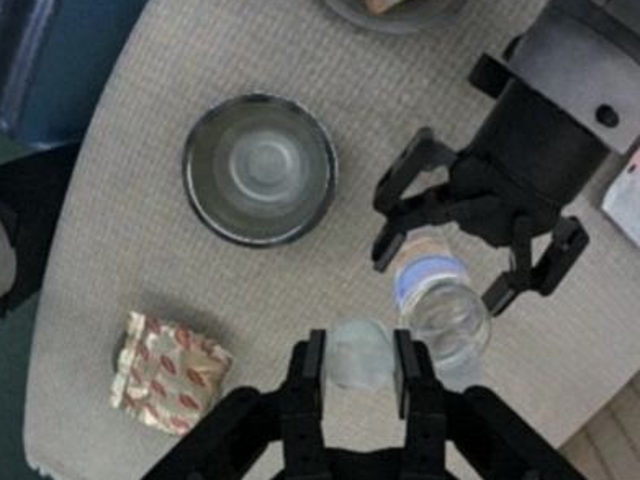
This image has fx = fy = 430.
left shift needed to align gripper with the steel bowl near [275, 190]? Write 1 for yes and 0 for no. 1
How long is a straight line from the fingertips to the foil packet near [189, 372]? 0.288 m.
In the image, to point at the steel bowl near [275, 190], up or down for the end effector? Up.
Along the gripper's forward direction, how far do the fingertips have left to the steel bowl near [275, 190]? 0.241 m.
